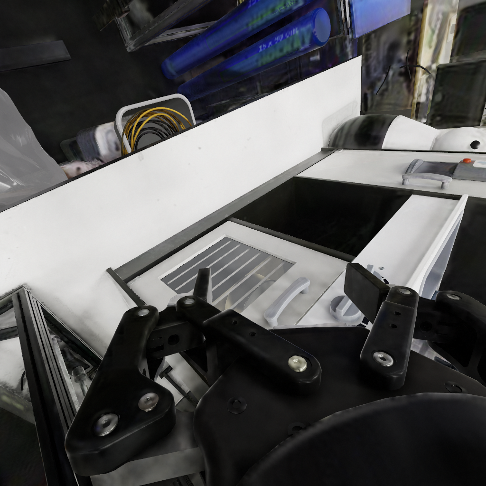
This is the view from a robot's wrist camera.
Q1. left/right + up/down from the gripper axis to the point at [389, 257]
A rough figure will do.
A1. Right by 24 cm, down by 8 cm

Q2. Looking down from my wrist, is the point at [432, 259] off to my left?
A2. No

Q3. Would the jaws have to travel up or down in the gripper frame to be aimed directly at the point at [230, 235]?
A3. Down

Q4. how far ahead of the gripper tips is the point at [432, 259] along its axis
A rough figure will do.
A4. 21 cm

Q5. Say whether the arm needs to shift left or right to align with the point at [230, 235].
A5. Left

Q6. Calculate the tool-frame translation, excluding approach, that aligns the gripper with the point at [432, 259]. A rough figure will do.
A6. Right by 30 cm, down by 8 cm

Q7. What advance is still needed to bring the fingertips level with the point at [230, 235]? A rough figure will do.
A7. 42 cm

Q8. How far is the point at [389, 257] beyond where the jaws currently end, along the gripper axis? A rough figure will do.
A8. 23 cm

